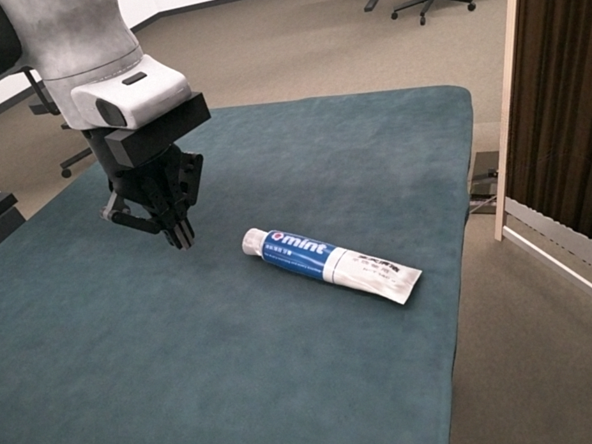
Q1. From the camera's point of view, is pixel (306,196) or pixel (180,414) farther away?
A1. pixel (306,196)

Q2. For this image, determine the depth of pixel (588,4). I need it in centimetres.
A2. 81.4

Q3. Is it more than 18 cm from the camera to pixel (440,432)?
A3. yes

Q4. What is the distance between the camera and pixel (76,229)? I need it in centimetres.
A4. 69.0

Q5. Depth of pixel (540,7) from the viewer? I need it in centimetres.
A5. 90.9

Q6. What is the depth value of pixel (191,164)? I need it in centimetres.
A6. 48.6

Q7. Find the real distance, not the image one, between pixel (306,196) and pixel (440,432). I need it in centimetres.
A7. 34.9

